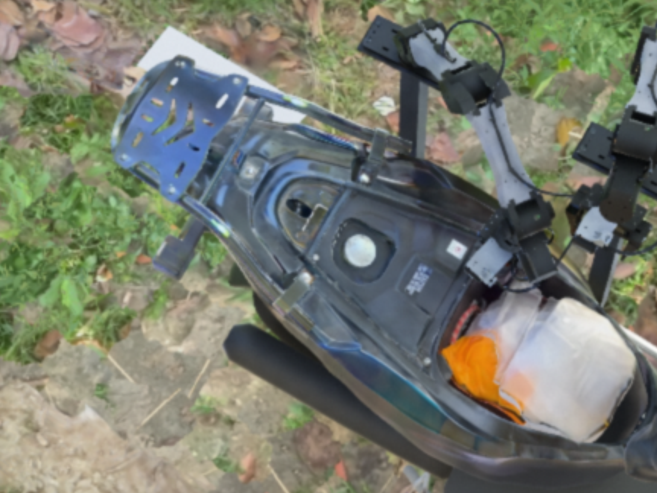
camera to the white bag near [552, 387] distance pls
4.38 metres
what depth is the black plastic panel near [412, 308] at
4.41 metres
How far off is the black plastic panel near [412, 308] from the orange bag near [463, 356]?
0.14 metres
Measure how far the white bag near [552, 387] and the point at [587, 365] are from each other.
0.08 metres
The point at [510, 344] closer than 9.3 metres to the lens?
yes
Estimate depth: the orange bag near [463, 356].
4.45 metres
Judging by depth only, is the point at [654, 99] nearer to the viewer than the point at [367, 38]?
yes
